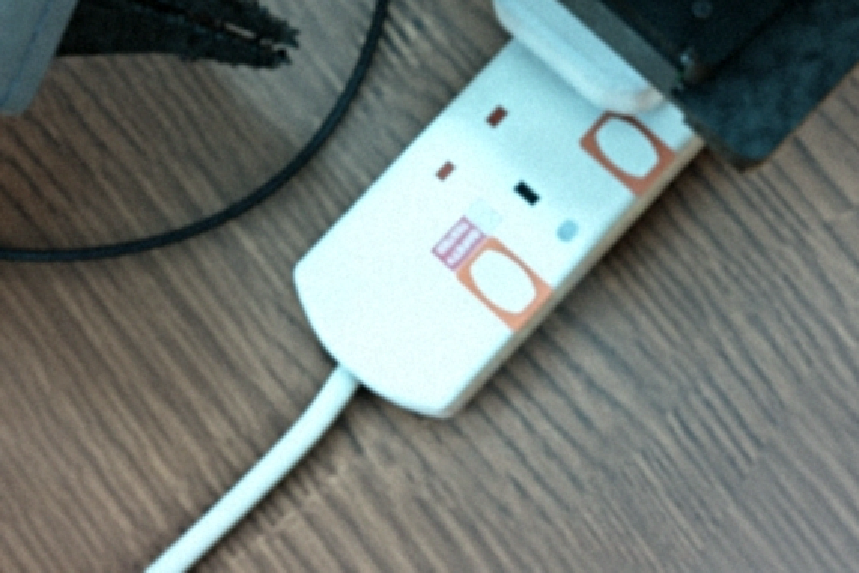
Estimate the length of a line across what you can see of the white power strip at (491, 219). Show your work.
Actual size: about 6.3 cm
Edges: (410, 145), (568, 290)
Apparent size = sqrt((568 - 410)^2 + (290 - 145)^2) = 214 px
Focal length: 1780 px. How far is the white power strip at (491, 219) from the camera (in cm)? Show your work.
Distance = focal length * actual size / apparent size = 1780 * 6.3 / 214 = 52.4 cm
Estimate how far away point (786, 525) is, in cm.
51.8
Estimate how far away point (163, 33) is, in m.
0.459
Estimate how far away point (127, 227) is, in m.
0.557
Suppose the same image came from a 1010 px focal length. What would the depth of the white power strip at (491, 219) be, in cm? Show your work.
Distance = focal length * actual size / apparent size = 1010 * 6.3 / 214 = 29.7 cm
